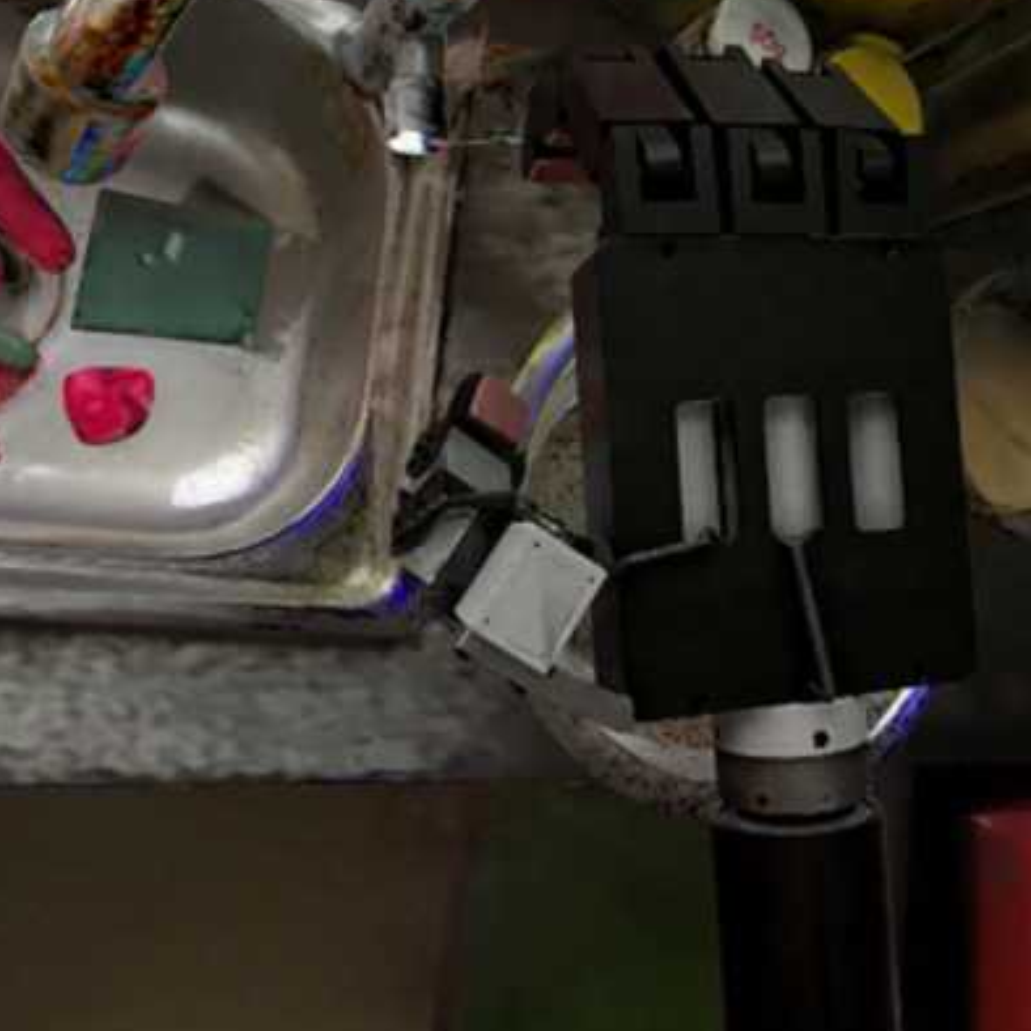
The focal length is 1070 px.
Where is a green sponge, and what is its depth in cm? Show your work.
Location: (145, 244)
Edges: (160, 337), (188, 207)
Size in the image = √((188 - 160)² + (337 - 207)²) = 133 px
Physical size ≈ 8.3 cm
Depth = focal length · physical size / size in the image = 1070 · 8.3 / 133 = 66.8 cm
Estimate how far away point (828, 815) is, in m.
0.297
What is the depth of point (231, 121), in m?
0.670
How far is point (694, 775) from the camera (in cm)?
50.9
